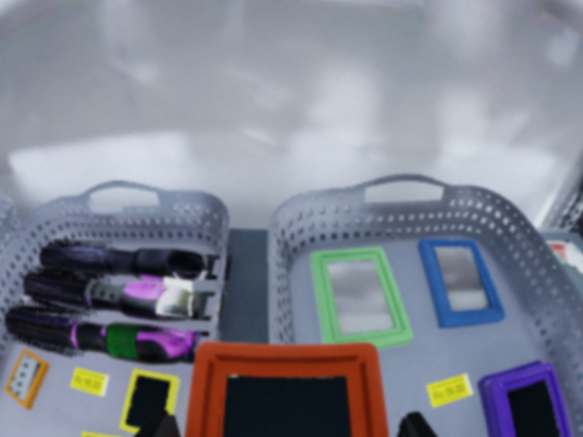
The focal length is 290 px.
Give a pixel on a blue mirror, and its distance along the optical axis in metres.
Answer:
(472,302), 0.233 metres

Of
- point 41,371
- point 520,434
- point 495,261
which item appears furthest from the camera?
point 495,261

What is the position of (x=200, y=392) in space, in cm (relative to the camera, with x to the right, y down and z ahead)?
(-3.4, 6.4, 9.1)

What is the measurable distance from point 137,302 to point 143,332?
3.2cm

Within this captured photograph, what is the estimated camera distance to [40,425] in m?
0.138

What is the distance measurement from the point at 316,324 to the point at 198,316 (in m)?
0.099

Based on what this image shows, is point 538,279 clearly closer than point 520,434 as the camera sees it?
No

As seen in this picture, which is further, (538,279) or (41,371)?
(538,279)

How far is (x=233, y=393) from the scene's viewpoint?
0.094 m

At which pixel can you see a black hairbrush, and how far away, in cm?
(156, 337), 18.8 cm

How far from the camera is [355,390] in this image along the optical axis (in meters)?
0.094

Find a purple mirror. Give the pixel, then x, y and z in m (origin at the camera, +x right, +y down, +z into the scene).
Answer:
(530, 401), at (0.186, 0.144, 0.139)

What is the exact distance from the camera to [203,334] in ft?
0.684

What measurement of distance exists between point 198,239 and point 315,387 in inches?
8.98

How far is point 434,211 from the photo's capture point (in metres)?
0.283

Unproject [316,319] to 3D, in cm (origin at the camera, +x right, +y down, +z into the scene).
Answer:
(2.1, 8.7, 23.9)

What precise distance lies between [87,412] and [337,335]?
223 mm

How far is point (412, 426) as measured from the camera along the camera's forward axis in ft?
0.228

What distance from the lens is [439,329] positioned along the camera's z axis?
224 mm

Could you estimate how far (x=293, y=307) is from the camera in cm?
24.5
